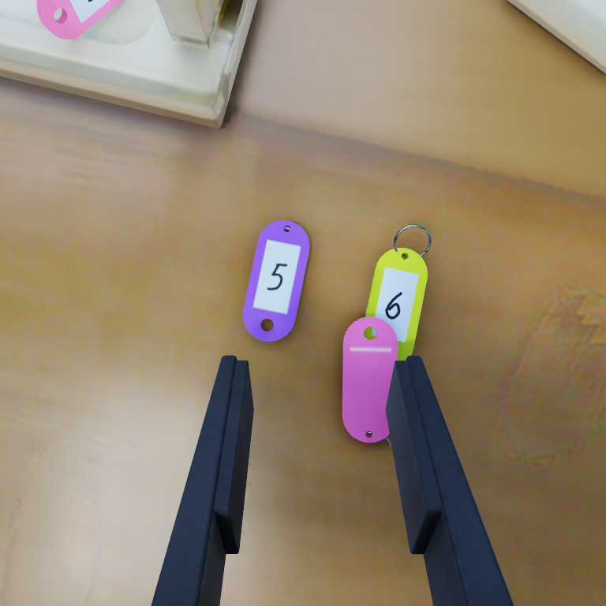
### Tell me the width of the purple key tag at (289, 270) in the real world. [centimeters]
2.1 cm

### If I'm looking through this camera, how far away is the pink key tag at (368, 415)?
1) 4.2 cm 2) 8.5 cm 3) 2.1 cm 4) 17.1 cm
4

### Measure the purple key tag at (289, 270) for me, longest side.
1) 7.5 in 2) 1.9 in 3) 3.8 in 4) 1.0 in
2

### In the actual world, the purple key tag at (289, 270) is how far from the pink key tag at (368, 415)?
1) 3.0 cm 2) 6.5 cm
2

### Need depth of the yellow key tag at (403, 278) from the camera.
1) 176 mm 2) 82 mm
1

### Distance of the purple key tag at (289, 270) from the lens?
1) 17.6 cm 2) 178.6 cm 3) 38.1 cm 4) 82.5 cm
1

